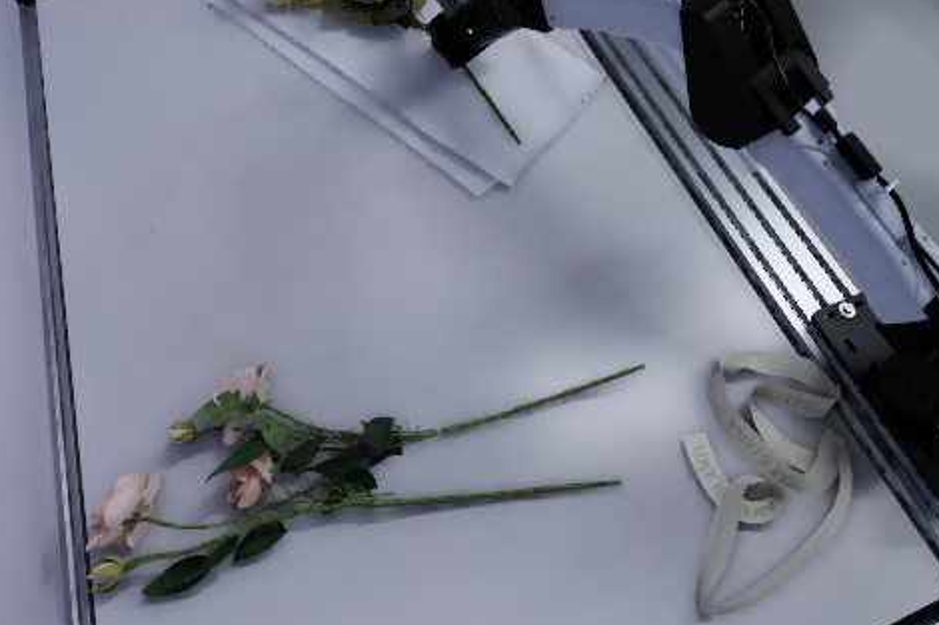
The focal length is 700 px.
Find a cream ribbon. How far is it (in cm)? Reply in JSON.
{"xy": [712, 554], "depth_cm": 62.2}
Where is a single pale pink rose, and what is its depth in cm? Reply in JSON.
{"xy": [122, 520], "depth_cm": 59.6}
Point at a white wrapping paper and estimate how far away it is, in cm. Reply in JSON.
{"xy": [406, 68], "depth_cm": 94.3}
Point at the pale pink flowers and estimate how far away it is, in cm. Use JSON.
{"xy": [250, 478], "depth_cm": 63.3}
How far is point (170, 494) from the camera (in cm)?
65.7
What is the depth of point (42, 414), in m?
0.69
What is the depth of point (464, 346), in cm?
73.5
